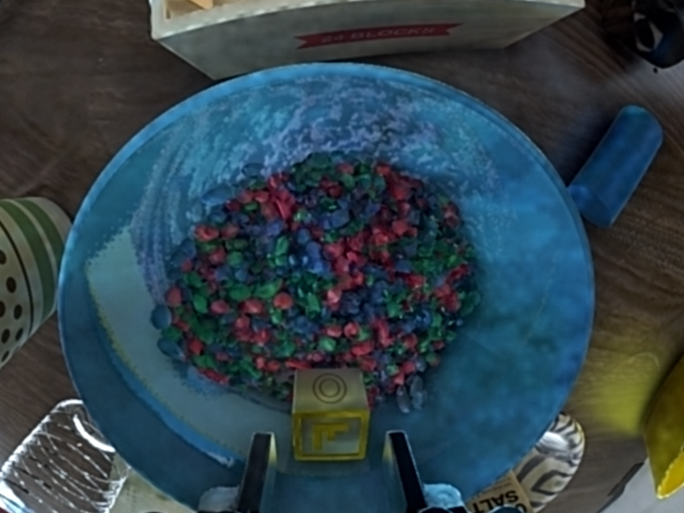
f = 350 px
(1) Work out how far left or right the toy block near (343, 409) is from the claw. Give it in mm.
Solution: 6 millimetres to the right
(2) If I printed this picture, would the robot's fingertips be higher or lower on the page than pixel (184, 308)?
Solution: lower
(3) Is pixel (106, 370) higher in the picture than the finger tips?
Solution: yes
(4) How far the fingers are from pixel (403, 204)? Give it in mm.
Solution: 95 millimetres
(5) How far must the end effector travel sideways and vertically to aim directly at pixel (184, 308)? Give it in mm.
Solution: 60 millimetres to the left, then 44 millimetres up
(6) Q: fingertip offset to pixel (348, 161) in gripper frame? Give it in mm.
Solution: 7 millimetres to the right, then 104 millimetres up, then 27 millimetres forward
